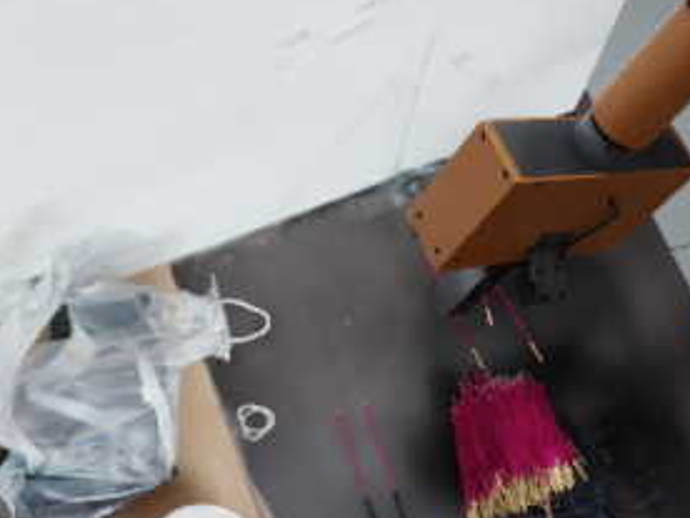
- Based on this photo, what's the distance between the point at 636,349 and the point at 328,469, in millimetres?
= 266
- How far are the point at 576,504 and the point at 608,203 from each other, in millimetres?
= 234
- I want the one farther from the camera, the point at 636,349 or the point at 608,203.
= point at 636,349
- how far away is the point at 126,499 from the camera in this shot
Report lengths in millimetres.
= 666
